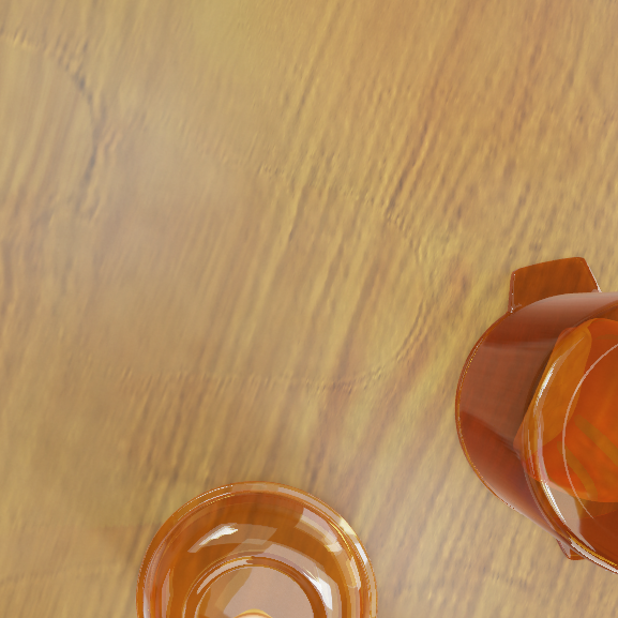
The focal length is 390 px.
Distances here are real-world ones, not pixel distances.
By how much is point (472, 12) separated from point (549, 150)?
57 mm

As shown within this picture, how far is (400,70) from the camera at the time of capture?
152mm

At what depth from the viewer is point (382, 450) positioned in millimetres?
147

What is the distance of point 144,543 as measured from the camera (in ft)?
0.449

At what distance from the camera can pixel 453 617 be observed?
0.486ft

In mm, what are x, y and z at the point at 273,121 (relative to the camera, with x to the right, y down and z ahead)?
(-15, -67, 147)

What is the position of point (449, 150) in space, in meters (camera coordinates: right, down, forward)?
(0.048, -0.056, 0.153)

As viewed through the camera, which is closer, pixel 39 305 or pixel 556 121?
pixel 39 305

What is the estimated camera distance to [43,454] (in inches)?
5.27

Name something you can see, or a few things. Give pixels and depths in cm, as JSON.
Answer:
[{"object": "reddish-brown pot", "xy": [552, 427], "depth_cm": 11.2}]

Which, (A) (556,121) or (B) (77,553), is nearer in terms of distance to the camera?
(B) (77,553)

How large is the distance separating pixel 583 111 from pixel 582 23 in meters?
0.031

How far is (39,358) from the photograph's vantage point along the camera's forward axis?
0.443ft

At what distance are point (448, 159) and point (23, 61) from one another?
6.28 inches

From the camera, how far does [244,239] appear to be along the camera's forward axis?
0.144 m

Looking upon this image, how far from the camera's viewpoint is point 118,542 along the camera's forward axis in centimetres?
13.6

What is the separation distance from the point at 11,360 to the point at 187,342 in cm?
6.7
